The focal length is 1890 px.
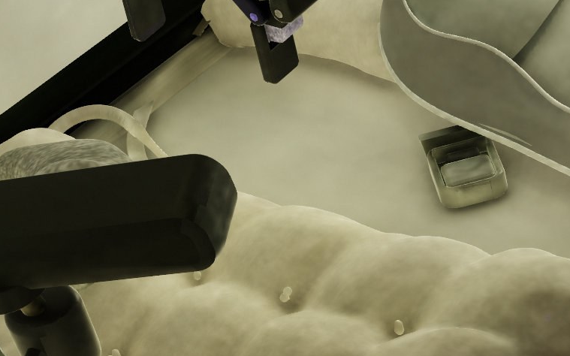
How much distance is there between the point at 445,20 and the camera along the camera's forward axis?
43.86 inches

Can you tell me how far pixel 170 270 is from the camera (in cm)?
65.2

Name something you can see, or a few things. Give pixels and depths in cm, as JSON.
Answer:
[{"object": "small rectangular holder", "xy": [452, 161], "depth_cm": 107.9}]

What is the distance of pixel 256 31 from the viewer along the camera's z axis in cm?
92.9

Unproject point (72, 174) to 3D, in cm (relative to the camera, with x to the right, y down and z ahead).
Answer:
(-7.5, -0.1, 66.9)

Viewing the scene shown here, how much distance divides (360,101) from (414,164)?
0.293ft

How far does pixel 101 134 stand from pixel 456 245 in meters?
0.347

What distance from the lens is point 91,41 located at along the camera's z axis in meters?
1.178

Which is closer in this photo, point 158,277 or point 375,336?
point 375,336

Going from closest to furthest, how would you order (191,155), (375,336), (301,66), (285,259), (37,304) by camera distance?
1. (191,155)
2. (37,304)
3. (375,336)
4. (285,259)
5. (301,66)

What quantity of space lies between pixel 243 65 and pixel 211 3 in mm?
48

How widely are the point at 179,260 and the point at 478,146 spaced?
1.528ft

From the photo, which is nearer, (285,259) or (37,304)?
(37,304)

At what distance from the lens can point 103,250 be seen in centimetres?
64.9

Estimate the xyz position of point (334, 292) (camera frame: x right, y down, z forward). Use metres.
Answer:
(0.024, 0.056, 0.918)

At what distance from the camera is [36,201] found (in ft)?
2.176

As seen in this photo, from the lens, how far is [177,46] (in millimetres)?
1246

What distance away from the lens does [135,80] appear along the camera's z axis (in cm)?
122.2
